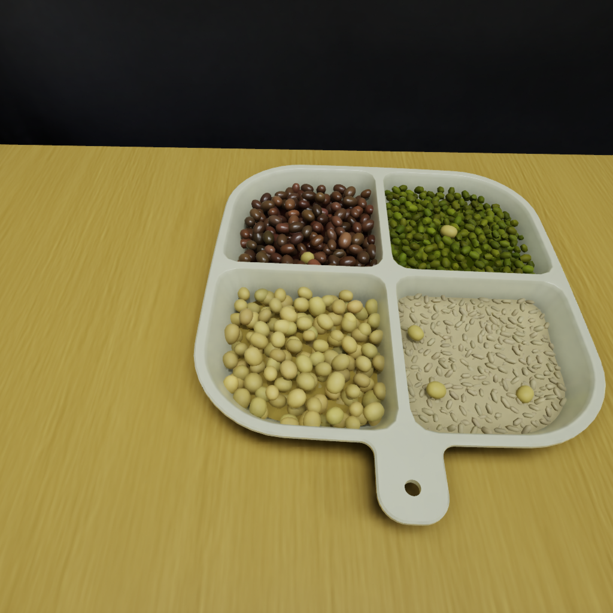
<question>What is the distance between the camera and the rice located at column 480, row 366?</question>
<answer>19.9cm.</answer>
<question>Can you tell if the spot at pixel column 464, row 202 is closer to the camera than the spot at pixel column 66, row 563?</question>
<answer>No.</answer>
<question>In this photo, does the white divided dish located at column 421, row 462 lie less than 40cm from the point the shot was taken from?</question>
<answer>Yes.</answer>
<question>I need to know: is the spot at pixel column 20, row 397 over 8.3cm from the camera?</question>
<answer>Yes.</answer>
